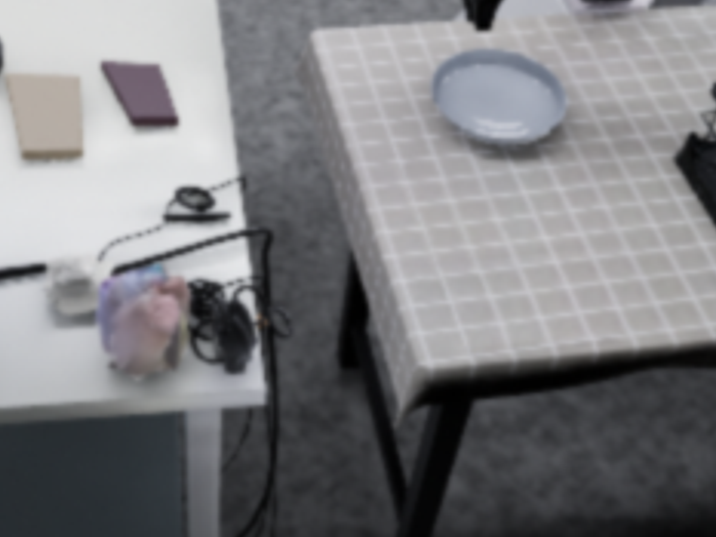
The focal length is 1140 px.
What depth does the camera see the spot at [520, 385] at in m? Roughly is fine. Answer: 1.3 m
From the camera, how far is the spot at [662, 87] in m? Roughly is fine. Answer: 1.6 m
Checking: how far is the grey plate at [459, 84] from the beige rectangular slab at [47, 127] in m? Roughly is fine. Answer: 0.6 m
